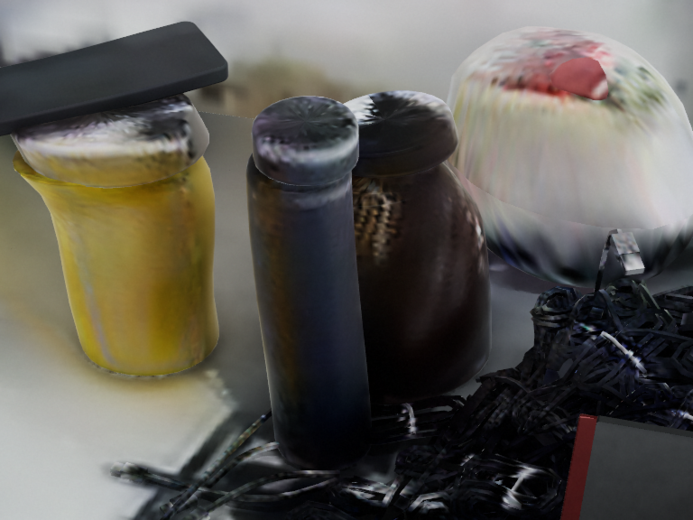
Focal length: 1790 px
From where this photo was taken, how far away is the yellow bottle at pixel column 139, row 241?
1) 198.1cm
2) 108.1cm
3) 59.0cm
2)
What is the depth value of the black flat case at pixel column 180, row 56?
1) 110.5cm
2) 176.0cm
3) 69.4cm
4) 280.5cm
1)
how far away is point column 679, row 169 from the camera in this shot
1) 114.4cm
2) 32.2cm
3) 60.7cm
1)
What's the distance from my viewpoint to the dark thermos at pixel column 312, row 336?
1) 101.1cm
2) 63.3cm
3) 39.7cm
4) 24.9cm
1)
Find the depth of point column 580, row 356.
1) 192.1cm
2) 361.9cm
3) 101.9cm
3)
Can you tell how far point column 645, row 92 is from the camera?
1) 79.2cm
2) 235.7cm
3) 113.9cm
4) 163.9cm
3)
What's the z-distance of point column 551, row 248 from the camera?
1) 382.2cm
2) 115.5cm
3) 210.2cm
2)
